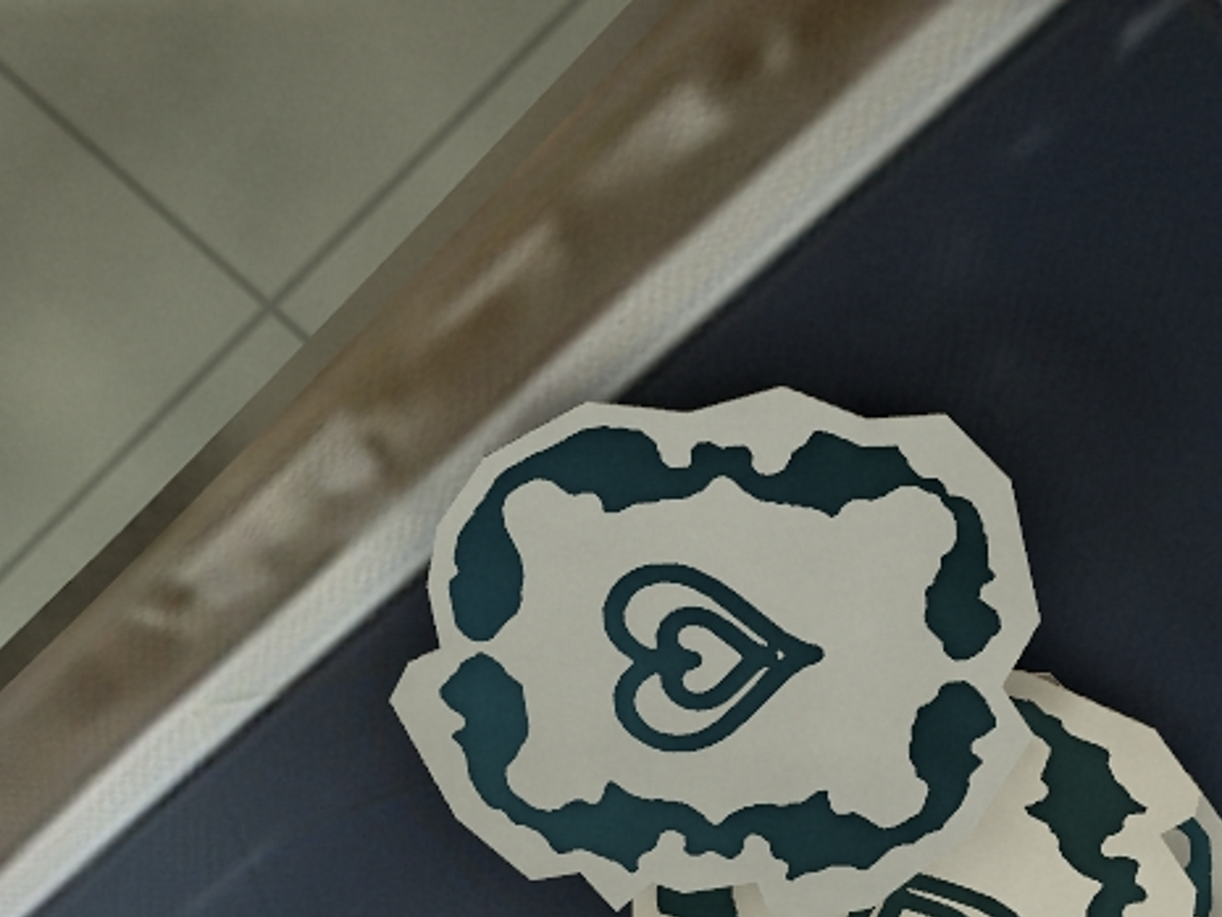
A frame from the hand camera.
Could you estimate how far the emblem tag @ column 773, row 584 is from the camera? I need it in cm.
17.1
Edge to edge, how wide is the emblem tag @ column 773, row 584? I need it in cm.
5.3
